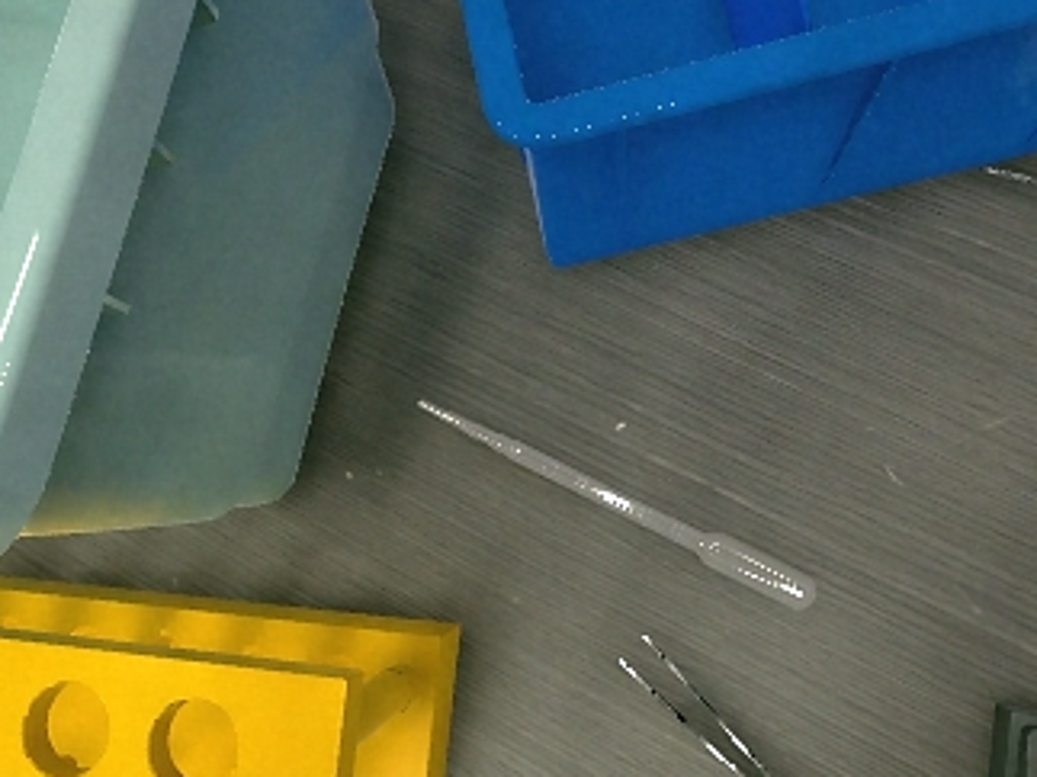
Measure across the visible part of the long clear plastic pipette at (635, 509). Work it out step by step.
Actual size: about 15.3 cm
Opposite edges: (420, 402), (815, 599)
Size in the image = sqrt((815 - 420)^2 + (599 - 402)^2) = 441 px
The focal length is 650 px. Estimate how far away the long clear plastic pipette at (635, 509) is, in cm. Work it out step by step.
Distance from the camera = focal length * actual size / size in the image = 650 * 15.3 / 441 = 22.6 cm
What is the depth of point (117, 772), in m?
0.150
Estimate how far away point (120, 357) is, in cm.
13.5
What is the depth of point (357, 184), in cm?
23.1
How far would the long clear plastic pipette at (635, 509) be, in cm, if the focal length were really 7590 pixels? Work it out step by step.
Distance from the camera = focal length * actual size / size in the image = 7590 * 15.3 / 441 = 263.3 cm
